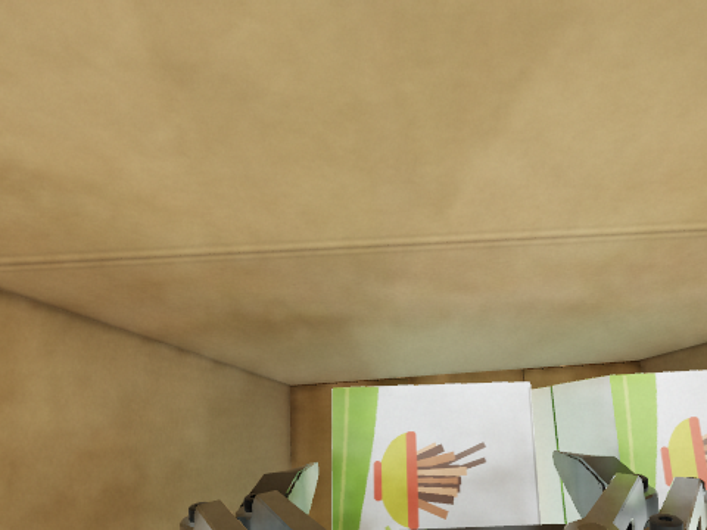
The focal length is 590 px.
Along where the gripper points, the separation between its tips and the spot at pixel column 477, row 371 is 25.4 centimeters.
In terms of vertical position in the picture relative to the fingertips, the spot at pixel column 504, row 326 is further up.
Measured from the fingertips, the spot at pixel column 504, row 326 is 6.4 centimeters away.
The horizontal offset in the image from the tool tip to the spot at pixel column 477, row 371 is 4.7 centimeters right.
